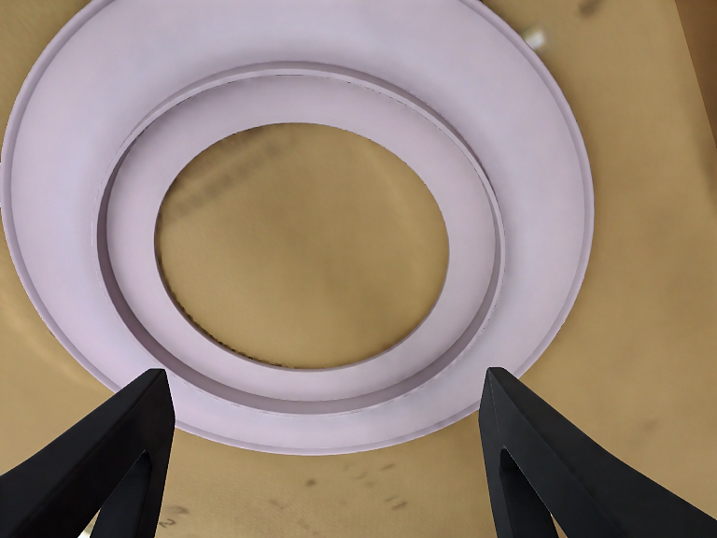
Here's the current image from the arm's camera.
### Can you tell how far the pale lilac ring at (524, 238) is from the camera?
194 mm or so.

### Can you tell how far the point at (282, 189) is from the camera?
187 mm or so.

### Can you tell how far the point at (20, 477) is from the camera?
69 mm or so.

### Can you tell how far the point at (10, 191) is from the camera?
183 mm or so.

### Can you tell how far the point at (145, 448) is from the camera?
94 mm or so.

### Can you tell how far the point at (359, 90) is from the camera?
166 mm or so.

